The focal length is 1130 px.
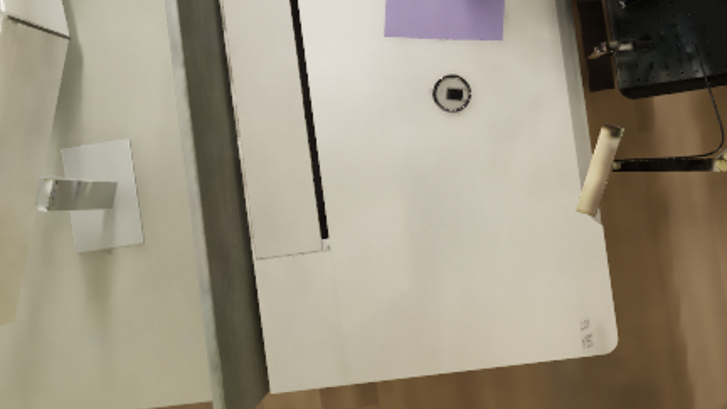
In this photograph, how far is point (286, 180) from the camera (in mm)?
2519

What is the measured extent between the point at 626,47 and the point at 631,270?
39.58 inches

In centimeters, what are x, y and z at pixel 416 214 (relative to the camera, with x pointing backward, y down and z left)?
(-250.0, 2.2, -11.7)

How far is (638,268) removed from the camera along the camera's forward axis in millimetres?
3177

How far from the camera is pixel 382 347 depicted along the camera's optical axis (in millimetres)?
2511

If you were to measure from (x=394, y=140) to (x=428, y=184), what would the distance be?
12.2 cm

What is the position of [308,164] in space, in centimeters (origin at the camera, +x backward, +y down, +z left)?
(-251.5, -9.0, 12.2)

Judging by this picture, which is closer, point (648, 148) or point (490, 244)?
point (490, 244)

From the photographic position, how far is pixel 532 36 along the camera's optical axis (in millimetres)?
2476

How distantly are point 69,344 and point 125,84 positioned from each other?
1.966ft

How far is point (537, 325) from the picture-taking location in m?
2.485

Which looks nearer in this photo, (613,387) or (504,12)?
(504,12)

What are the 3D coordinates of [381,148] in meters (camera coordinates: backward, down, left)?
(-2.504, -0.123, -0.039)

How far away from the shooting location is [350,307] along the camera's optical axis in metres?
2.514

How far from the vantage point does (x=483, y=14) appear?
2.480 m

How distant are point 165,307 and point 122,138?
0.392 m

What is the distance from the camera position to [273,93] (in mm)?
2518

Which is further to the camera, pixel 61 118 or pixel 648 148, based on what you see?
pixel 648 148

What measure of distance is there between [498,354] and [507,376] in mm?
741

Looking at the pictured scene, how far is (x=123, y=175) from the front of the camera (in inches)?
99.94

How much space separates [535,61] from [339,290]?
66.5 centimetres
